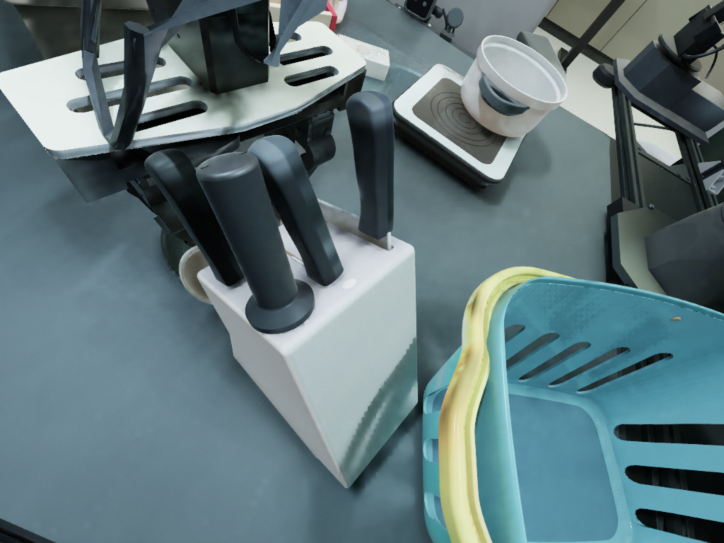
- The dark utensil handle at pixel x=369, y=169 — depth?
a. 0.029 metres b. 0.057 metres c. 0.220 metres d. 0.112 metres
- d
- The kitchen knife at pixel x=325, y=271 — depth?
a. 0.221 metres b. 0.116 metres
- b
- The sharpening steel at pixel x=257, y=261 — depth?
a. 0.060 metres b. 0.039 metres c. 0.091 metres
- c
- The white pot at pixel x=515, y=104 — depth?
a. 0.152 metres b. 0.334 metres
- b
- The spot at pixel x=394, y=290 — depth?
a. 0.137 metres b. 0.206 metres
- a
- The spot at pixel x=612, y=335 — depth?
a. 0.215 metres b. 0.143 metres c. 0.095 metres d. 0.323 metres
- a
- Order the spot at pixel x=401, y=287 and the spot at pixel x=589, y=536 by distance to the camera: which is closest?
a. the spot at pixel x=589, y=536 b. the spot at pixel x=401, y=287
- b
